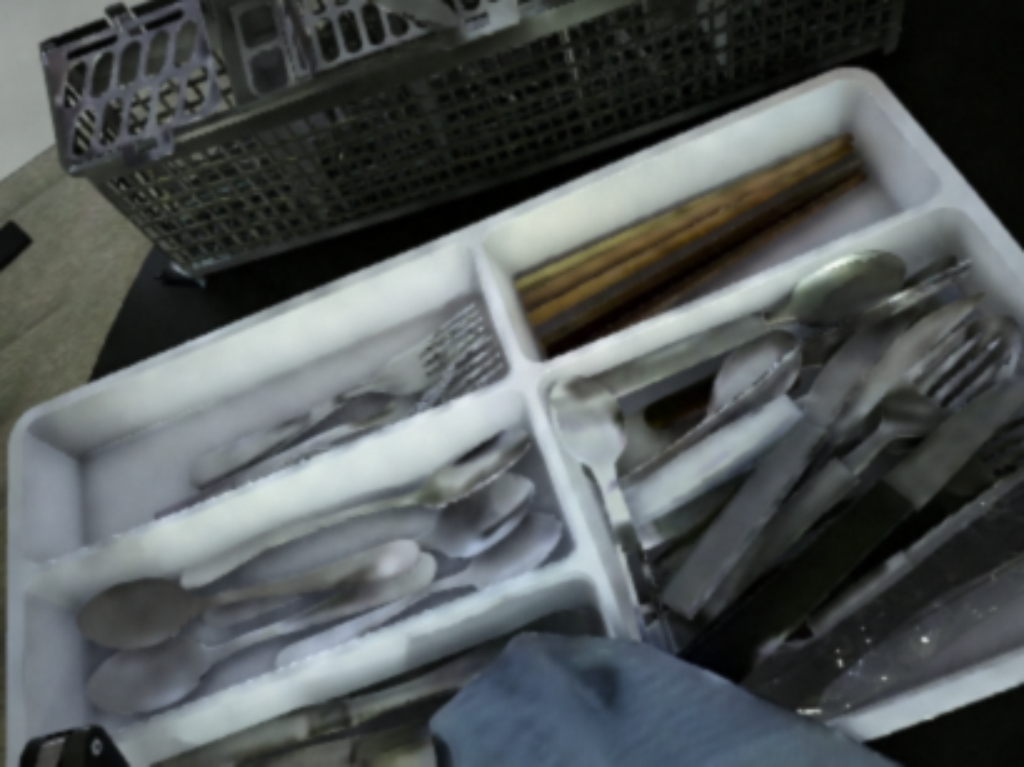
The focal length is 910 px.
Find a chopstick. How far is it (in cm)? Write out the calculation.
Location: (663, 251)
Edge pixels: (529, 320), (853, 145)
Span in the image = sqrt((853 - 529)**2 + (320 - 145)**2) = 368 px
Real span ~ 19.8 cm
Distance from the camera = focal length * real span / span in the image = 910 * 19.8 / 368 = 49.0 cm
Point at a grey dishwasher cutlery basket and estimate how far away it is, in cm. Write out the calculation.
Location: (101, 56)
Edge pixels: (45, 74), (809, 74)
Span in the image = 809 - 45 = 764 px
Real span ~ 42.7 cm
Distance from the camera = focal length * real span / span in the image = 910 * 42.7 / 764 = 50.9 cm
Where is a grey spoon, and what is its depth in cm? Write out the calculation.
Location: (840, 296)
Edge pixels: (614, 397), (903, 262)
Span in the image = sqrt((903 - 614)**2 + (397 - 262)**2) = 319 px
Real span ~ 15.0 cm
Distance from the camera = focal length * real span / span in the image = 910 * 15.0 / 319 = 42.8 cm
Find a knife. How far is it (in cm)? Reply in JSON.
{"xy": [812, 578], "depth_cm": 36.5}
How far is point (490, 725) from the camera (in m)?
0.350
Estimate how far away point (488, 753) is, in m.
0.345
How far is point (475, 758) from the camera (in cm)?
34.4
